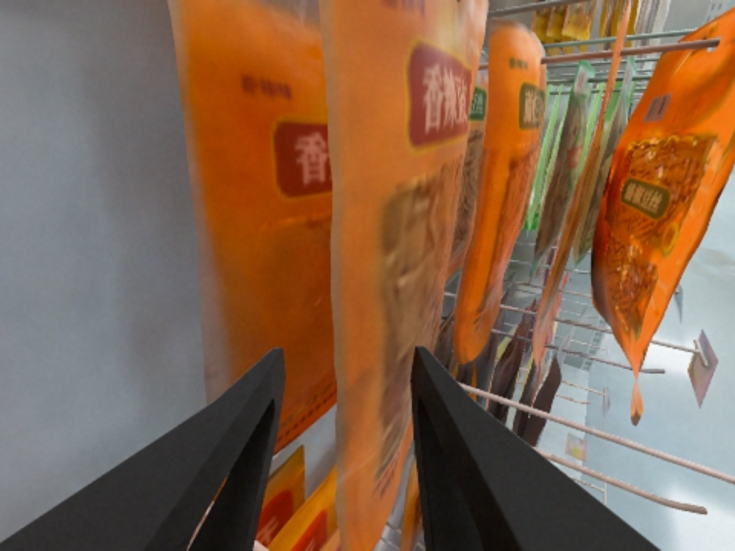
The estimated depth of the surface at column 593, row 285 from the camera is 15.5 in.
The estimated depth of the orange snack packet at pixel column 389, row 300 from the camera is 4.9 in.
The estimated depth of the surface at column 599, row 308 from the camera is 15.2 in.
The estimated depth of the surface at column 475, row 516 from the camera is 2.3 in.
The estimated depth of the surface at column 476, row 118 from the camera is 13.6 in.
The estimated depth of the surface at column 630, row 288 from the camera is 11.2 in.
